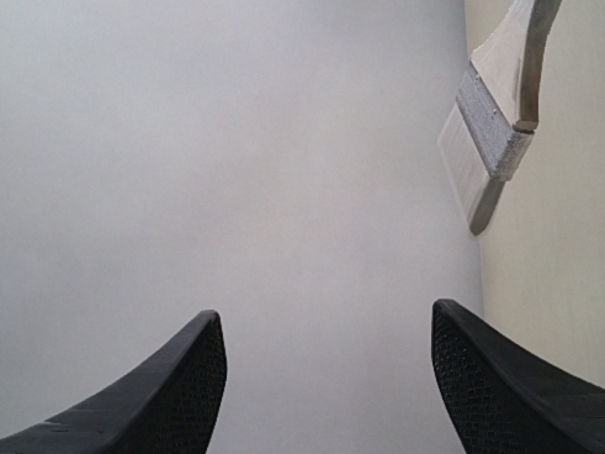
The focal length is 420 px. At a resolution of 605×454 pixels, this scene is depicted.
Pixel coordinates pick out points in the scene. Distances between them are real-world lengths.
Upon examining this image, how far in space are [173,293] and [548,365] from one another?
480 millimetres

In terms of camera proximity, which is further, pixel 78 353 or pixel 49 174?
pixel 49 174

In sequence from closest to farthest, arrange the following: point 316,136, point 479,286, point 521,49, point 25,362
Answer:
point 521,49 → point 25,362 → point 479,286 → point 316,136

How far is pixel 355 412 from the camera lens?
478 mm

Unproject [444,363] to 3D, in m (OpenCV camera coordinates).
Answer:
(0.038, 0.036, 0.112)

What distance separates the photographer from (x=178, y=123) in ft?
1.978

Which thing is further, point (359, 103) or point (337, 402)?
point (359, 103)

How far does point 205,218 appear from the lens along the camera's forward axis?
551 millimetres

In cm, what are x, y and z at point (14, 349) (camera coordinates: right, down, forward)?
(-32.6, 13.8, 47.6)

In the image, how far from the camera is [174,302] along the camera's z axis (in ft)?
1.667

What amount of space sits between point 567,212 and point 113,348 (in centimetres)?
50.2

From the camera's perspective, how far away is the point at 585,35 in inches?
15.74

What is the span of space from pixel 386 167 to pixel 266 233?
0.659ft

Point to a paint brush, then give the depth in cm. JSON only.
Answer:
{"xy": [503, 64], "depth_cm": 21.7}

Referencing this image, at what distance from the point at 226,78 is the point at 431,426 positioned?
552mm

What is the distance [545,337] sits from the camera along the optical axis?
1.338 feet

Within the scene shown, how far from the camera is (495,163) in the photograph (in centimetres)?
21.3

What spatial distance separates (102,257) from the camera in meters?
0.522
